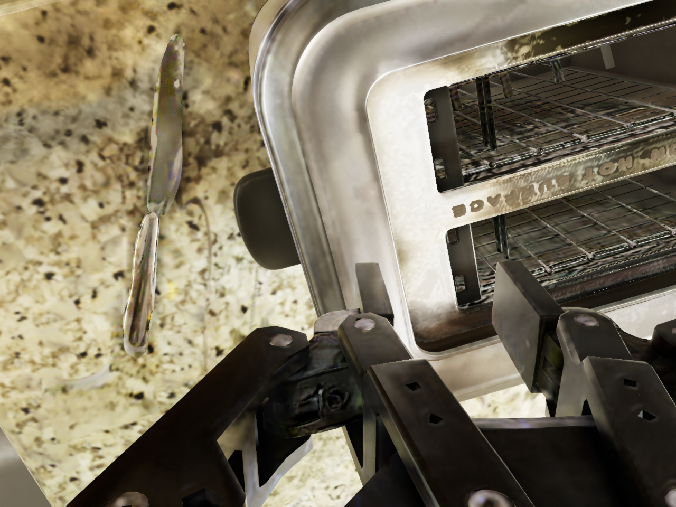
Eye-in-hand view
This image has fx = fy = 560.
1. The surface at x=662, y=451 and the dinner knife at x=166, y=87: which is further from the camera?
Between the surface at x=662, y=451 and the dinner knife at x=166, y=87, the more distant from the lens is the dinner knife at x=166, y=87.
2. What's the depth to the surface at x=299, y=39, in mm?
From the viewpoint of this photo, the surface at x=299, y=39 is 176 millimetres away.
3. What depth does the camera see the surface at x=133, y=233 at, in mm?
The surface at x=133, y=233 sits 393 millimetres from the camera.
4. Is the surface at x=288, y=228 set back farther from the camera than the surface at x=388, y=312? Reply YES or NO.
YES
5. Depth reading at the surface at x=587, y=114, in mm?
The camera is separated from the surface at x=587, y=114 by 277 millimetres.
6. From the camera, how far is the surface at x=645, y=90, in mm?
From where the picture was taken, the surface at x=645, y=90 is about 290 millimetres away.
